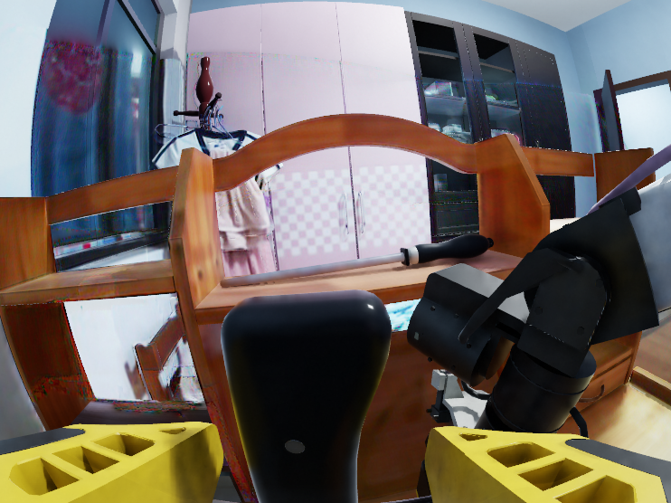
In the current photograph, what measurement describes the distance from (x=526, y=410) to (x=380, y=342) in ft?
0.497

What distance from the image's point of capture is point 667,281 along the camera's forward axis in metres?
0.074

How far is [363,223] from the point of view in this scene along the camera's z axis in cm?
151.6

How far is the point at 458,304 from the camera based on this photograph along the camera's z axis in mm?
185

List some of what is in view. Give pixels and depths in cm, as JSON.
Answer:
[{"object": "black handled knife", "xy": [293, 399], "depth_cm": 5.3}, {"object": "silver honing rod", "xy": [473, 250], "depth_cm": 32.5}]

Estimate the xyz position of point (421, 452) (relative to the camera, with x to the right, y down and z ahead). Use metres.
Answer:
(0.104, 0.245, 0.312)

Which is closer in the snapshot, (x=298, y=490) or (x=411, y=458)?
(x=298, y=490)

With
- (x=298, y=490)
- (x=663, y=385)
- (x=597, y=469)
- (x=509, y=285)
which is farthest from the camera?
(x=663, y=385)

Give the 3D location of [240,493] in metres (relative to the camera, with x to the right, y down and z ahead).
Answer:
(-0.116, 0.292, 0.283)

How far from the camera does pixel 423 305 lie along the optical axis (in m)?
0.205

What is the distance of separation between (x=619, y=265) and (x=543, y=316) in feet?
0.136

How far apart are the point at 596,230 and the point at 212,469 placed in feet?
0.530

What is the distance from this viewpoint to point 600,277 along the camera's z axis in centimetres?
9.1

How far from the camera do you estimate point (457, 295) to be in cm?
18.6

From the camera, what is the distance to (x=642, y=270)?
0.082 metres

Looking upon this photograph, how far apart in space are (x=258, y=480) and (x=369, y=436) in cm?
31.8

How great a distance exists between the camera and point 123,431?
49 millimetres

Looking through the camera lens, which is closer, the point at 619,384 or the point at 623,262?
the point at 623,262
